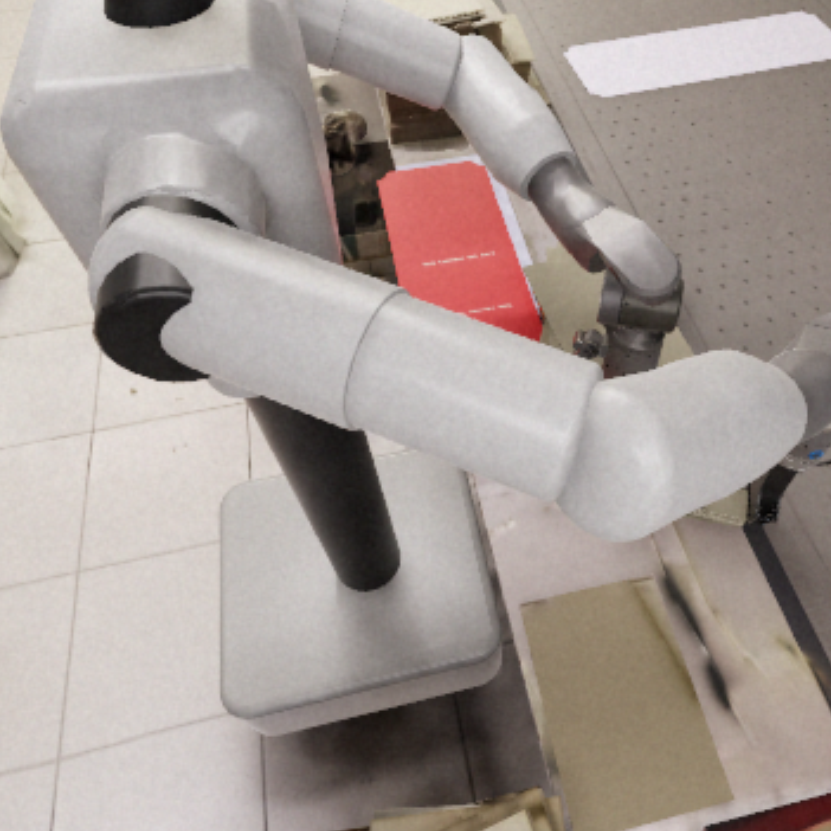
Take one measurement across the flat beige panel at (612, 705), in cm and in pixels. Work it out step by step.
Physical span: about 15.9 cm
Edges: (546, 724), (693, 683)
Apparent span = sqrt((693 - 546)^2 + (724 - 683)^2) = 153 px
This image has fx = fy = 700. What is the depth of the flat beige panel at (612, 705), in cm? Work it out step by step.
Distance = focal length * physical span / apparent span = 700 * 15.9 / 153 = 72.7 cm
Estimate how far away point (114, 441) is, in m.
1.825
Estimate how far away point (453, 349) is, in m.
0.372
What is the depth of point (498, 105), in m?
0.731
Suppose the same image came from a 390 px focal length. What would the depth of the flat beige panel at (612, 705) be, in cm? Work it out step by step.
Distance = focal length * physical span / apparent span = 390 * 15.9 / 153 = 40.5 cm
